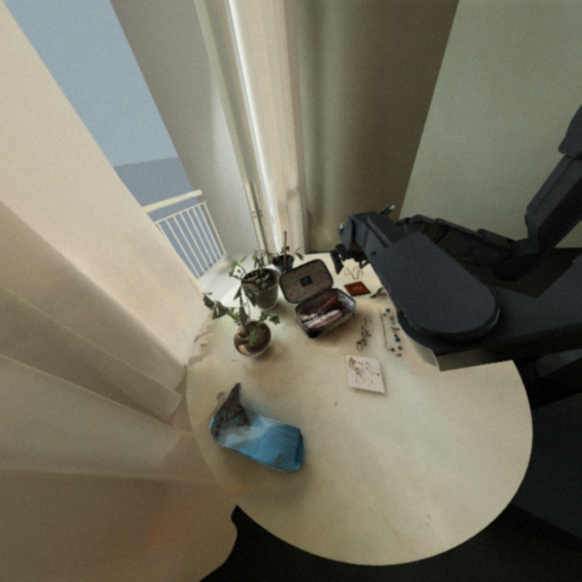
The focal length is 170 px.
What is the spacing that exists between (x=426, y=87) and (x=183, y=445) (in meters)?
2.499

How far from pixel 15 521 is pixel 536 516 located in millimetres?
1153

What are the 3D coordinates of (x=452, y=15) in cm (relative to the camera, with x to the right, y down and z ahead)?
(105.0, -178.9, 109.8)

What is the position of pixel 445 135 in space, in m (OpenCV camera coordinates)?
(1.315, -1.323, 1.441)

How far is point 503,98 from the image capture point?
125.7 centimetres

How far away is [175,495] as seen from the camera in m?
0.358

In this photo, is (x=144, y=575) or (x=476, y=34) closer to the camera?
(x=144, y=575)

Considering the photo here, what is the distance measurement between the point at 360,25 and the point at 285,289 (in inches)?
78.42

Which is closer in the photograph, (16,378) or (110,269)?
(16,378)

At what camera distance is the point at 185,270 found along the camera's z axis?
567 millimetres

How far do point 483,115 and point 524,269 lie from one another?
5.638 feet

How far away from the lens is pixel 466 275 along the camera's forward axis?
0.189m

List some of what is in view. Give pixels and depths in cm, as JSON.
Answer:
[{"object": "blue container", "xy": [288, 441], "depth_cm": 30.1}, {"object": "white earring card", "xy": [368, 367], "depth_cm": 43.2}, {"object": "open navy zip case", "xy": [296, 284], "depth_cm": 59.9}, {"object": "plant", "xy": [266, 294], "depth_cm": 57.6}]

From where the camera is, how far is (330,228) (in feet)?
6.949

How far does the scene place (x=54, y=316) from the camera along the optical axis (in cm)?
26.6

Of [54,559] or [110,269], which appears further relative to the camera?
[110,269]

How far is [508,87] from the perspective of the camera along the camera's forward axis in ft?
4.010

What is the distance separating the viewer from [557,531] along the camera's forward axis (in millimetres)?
501
